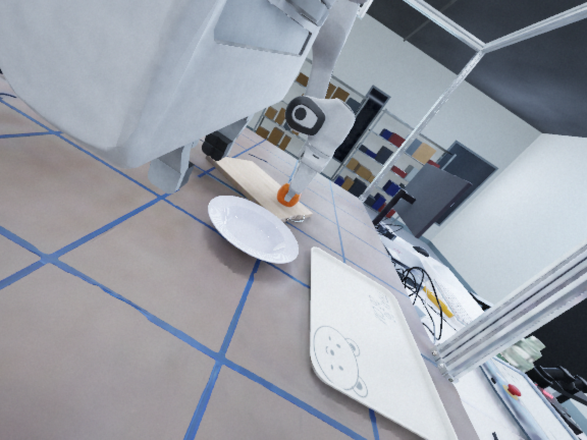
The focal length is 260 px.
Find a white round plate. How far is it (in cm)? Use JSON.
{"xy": [244, 226], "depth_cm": 60.4}
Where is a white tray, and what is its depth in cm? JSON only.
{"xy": [360, 363], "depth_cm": 44.4}
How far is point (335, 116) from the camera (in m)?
0.667
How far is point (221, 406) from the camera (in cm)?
28.1
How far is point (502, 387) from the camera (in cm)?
73.1
